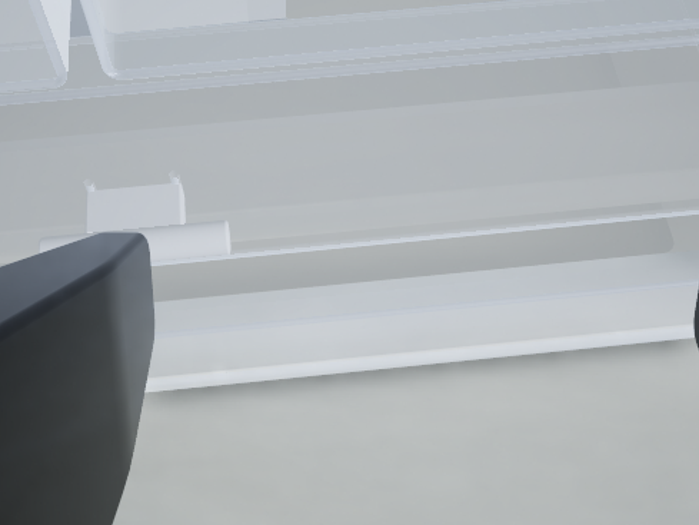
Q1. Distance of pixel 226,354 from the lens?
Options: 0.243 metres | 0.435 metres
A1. 0.243 metres

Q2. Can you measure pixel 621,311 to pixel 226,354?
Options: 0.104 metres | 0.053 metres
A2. 0.104 metres

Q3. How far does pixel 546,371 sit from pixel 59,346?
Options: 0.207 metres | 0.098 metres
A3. 0.207 metres

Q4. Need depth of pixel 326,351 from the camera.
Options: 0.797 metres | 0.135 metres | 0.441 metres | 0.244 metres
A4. 0.244 metres

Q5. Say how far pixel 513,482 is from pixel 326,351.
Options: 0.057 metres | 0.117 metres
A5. 0.057 metres

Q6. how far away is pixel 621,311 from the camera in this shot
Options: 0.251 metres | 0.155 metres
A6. 0.251 metres

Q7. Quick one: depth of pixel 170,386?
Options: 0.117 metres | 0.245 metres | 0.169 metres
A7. 0.245 metres

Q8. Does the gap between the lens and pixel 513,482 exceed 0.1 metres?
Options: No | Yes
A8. Yes

